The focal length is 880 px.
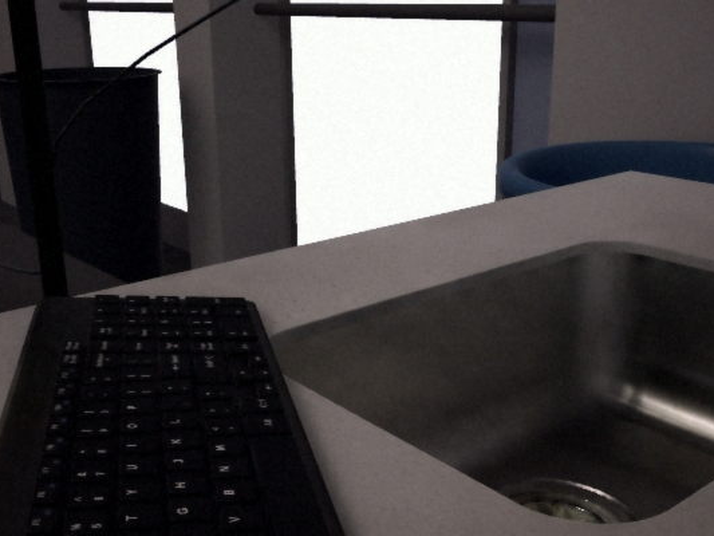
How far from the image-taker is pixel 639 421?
2.461 feet

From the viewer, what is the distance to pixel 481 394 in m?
0.707

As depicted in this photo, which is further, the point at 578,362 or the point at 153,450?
the point at 578,362

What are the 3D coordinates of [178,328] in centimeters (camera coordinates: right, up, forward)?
(-10.3, -3.5, 50.9)

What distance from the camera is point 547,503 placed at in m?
0.647

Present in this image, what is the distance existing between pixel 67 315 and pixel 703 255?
483 millimetres

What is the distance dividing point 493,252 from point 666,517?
37.6 cm

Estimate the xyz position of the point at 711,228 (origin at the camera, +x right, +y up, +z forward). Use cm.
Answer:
(31.3, 3.5, 77.6)

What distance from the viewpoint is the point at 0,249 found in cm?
122.6

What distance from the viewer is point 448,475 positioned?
386mm

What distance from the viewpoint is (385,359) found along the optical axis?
627 millimetres

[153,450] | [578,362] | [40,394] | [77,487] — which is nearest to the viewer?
[77,487]

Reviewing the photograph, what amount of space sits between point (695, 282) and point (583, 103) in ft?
3.702

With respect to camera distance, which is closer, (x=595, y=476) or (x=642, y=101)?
(x=595, y=476)

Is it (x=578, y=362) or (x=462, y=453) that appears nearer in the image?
(x=462, y=453)

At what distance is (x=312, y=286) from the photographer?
2.082ft

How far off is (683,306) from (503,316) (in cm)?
15.5

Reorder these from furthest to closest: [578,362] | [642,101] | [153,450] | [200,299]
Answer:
[642,101] > [578,362] > [200,299] > [153,450]

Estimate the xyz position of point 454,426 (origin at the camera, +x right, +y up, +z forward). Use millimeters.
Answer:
(77, -125, 693)

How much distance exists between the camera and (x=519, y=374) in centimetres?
73.3

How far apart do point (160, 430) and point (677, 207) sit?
0.622 m

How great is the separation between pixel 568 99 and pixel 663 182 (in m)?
0.880

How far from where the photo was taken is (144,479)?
34.8 centimetres
